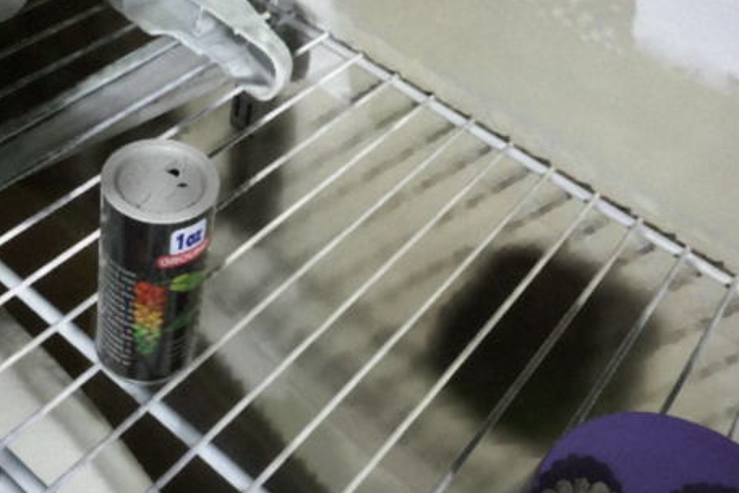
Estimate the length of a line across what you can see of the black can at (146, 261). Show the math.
Physical span ≈ 3.8 cm
Opposite edges: (99, 260), (207, 264)
Span in pixels = sqrt((207 - 99)^2 + (264 - 260)^2) = 108 px
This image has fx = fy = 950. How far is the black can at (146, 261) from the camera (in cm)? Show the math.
Distance = focal length * physical span / span in pixels = 950 * 3.8 / 108 = 33.4 cm
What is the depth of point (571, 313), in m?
0.422
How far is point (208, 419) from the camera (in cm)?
92.7
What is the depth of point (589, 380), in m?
0.593
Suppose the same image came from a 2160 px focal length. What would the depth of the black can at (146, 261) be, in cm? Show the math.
Distance = focal length * physical span / span in pixels = 2160 * 3.8 / 108 = 76.0 cm
